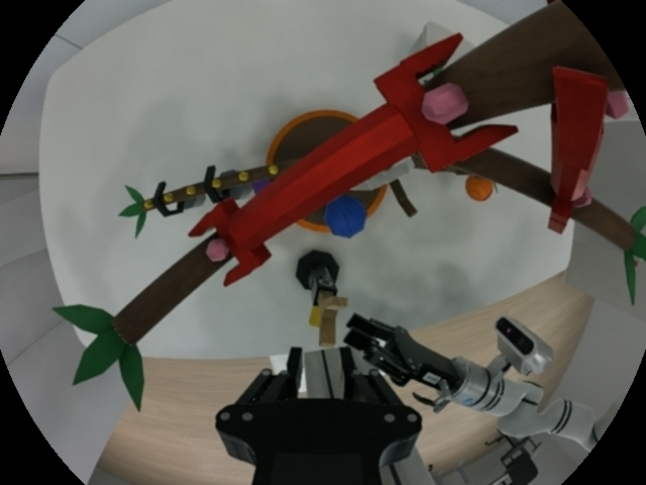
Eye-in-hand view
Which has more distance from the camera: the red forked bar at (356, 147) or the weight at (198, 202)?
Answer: the weight
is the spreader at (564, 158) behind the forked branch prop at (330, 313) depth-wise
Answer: Nope.
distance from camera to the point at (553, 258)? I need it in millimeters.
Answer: Maybe 360 mm.
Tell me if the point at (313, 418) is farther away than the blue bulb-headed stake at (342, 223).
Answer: Nope.
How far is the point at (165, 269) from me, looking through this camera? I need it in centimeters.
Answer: It's 27 cm away.
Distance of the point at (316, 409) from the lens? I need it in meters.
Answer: Its depth is about 0.08 m.
